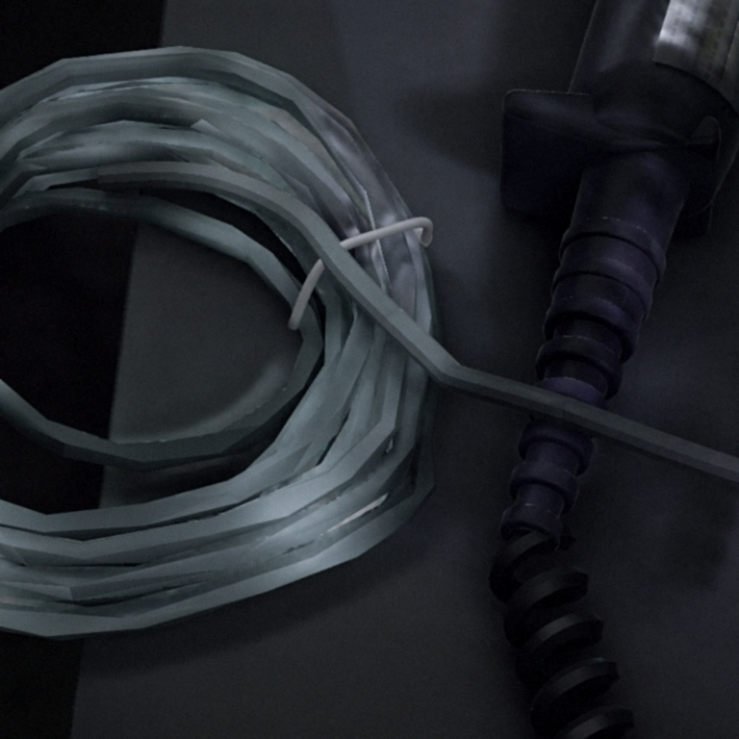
Checking: how far is the spot at pixel (202, 0) from my camera right now? Roughly is fine.
25 inches
Report the depth value at the grey cord @ (530, 403). Roughly is fine.
21 inches
Estimate how far from the lens the spot at pixel (559, 603) is. Roughly is fine.
21 inches
Say the depth of the spot at pixel (638, 101). Roughly is fine.
23 inches
Report the point-to-point distance between the spot at pixel (202, 0) and the spot at pixel (559, 603). Roughly is fine.
7 inches
Checking: how far is the spot at pixel (278, 608) from my camera right now? Roughly is fine.
22 inches
